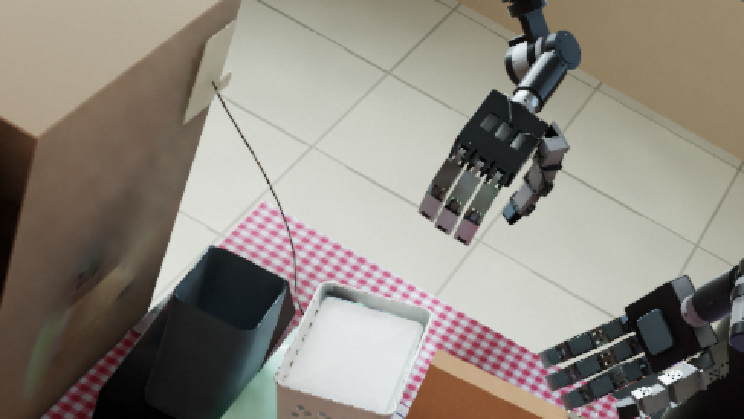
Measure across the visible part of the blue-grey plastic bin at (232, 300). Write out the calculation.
Physical span ≈ 20.4 cm
Edge pixels: (172, 417), (250, 261)
Span in the image = sqrt((250 - 172)^2 + (417 - 261)^2) = 174 px
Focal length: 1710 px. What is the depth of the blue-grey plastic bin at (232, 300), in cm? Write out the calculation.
Distance from the camera = focal length * physical span / span in the image = 1710 * 20.4 / 174 = 200.5 cm
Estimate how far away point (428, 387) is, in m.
1.821
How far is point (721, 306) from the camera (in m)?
2.157
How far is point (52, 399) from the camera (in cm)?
212.1
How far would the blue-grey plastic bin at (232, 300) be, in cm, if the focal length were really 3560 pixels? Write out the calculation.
Distance from the camera = focal length * physical span / span in the image = 3560 * 20.4 / 174 = 417.4 cm
